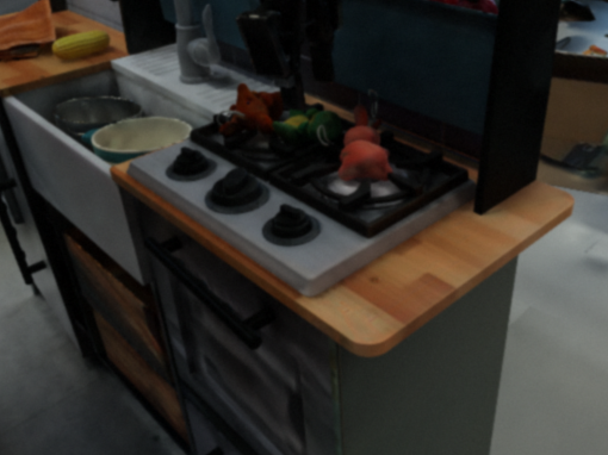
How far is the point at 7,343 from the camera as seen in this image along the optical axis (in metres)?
1.350

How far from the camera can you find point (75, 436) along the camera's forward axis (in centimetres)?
113.6

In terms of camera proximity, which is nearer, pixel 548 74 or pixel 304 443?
pixel 548 74

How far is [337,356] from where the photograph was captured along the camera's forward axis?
0.521 metres

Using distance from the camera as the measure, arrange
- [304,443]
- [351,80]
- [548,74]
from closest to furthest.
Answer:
[548,74], [304,443], [351,80]

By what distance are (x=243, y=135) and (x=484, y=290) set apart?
11.72 inches

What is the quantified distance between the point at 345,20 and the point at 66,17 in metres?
0.750

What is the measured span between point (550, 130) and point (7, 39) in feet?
4.978

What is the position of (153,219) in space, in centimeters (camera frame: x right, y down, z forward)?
(-16.3, -0.9, 72.7)

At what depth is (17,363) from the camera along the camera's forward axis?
129.9cm

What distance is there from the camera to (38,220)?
1.058m

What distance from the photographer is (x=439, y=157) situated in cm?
61.8

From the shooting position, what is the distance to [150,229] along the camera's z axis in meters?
0.745

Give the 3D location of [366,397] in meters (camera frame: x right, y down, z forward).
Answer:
(0.058, 0.153, 0.576)

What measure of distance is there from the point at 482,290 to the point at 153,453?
27.24 inches

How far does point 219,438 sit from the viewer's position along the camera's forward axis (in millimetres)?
862

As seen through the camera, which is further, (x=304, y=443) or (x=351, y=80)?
(x=351, y=80)

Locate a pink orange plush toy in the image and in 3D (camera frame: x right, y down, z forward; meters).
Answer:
[372,163], at (0.065, -0.059, 0.587)
